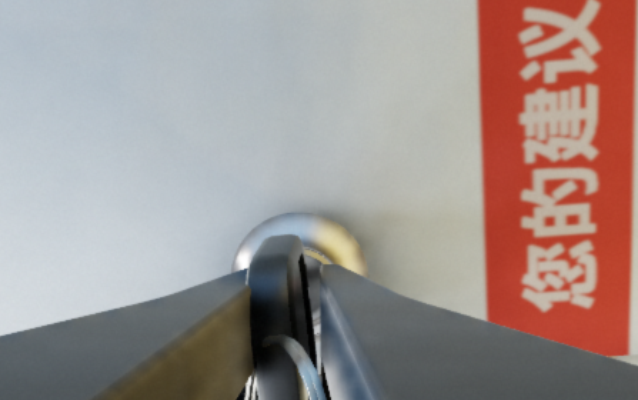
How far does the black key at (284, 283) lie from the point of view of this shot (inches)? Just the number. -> 2.6
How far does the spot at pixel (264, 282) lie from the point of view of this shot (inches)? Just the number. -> 2.6
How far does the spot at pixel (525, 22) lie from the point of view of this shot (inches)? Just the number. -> 3.5
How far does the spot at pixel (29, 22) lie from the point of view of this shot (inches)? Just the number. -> 3.6
